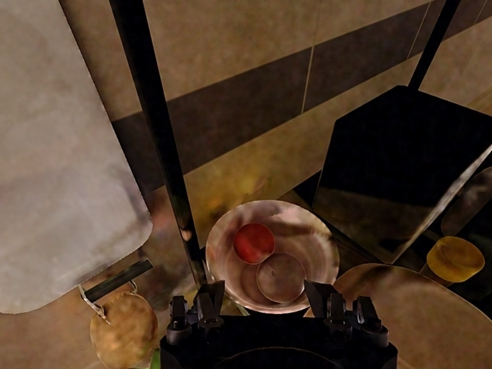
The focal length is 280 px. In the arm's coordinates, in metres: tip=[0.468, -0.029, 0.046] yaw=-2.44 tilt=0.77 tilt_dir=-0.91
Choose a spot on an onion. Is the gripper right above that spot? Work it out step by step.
Onion: pixel (283, 284)
Spot straight below the gripper: (261, 307)
Error right in the picture ≈ 0.023 m
Error up in the picture ≈ 0.029 m
Picture right, in the arm's axes = (cos(yaw), sin(yaw)) = (cos(-2.44), sin(-2.44)) = (-0.764, -0.645)
Picture up, in the arm's axes = (-sin(yaw), cos(yaw)) = (0.645, -0.764)
Move = error right · picture right + error up · picture up = 0.023 · (-0.764, -0.645) + 0.029 · (0.645, -0.764) = (0.001, -0.037) m
New position = tip + move = (0.468, -0.029) + (0.001, -0.037) = (0.469, -0.066) m
Distance to move = √(0.001² + (-0.037)²) = 0.037 m
Lined up (within 0.02 m)? 0.037 ≥ 0.02, so no
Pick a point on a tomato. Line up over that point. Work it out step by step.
Tomato: pixel (255, 244)
Spot straight below the gripper: (261, 307)
Error right in the picture ≈ -0.005 m
Error up in the picture ≈ 0.067 m
Picture right, in the arm's axes = (cos(yaw), sin(yaw)) = (cos(-2.44), sin(-2.44)) = (-0.764, -0.645)
Picture up, in the arm's axes = (-sin(yaw), cos(yaw)) = (0.645, -0.764)
Move = error right · picture right + error up · picture up = -0.005 · (-0.764, -0.645) + 0.067 · (0.645, -0.764) = (0.047, -0.048) m
New position = tip + move = (0.468, -0.029) + (0.047, -0.048) = (0.515, -0.077) m
Distance to move = √(0.047² + (-0.048)²) = 0.067 m
Lined up already (within 0.02 m)? 0.067 ≥ 0.02, so no
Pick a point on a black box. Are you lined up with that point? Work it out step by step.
Black box: pixel (376, 153)
Spot straight below the gripper: (261, 307)
Error right in the picture ≈ 0.118 m
Error up in the picture ≈ 0.129 m
Picture right, in the arm's axes = (cos(yaw), sin(yaw)) = (cos(-2.44), sin(-2.44)) = (-0.764, -0.645)
Picture up, in the arm's axes = (-sin(yaw), cos(yaw)) = (0.645, -0.764)
Move = error right · picture right + error up · picture up = 0.118 · (-0.764, -0.645) + 0.129 · (0.645, -0.764) = (-0.007, -0.175) m
New position = tip + move = (0.468, -0.029) + (-0.007, -0.175) = (0.461, -0.204) m
Distance to move = √((-0.007)² + (-0.175)²) = 0.175 m
Lined up (within 0.02 m)? 0.175 ≥ 0.02, so no
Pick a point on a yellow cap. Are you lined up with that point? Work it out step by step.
Yellow cap: pixel (455, 250)
Spot straight below the gripper: (261, 307)
Error right in the picture ≈ 0.190 m
Error up in the picture ≈ 0.049 m
Picture right, in the arm's axes = (cos(yaw), sin(yaw)) = (cos(-2.44), sin(-2.44)) = (-0.764, -0.645)
Picture up, in the arm's axes = (-sin(yaw), cos(yaw)) = (0.645, -0.764)
Move = error right · picture right + error up · picture up = 0.190 · (-0.764, -0.645) + 0.049 · (0.645, -0.764) = (-0.114, -0.160) m
New position = tip + move = (0.468, -0.029) + (-0.114, -0.160) = (0.354, -0.189) m
Distance to move = √((-0.114)² + (-0.160)²) = 0.196 m
Lined up (within 0.02 m)? 0.196 ≥ 0.02, so no
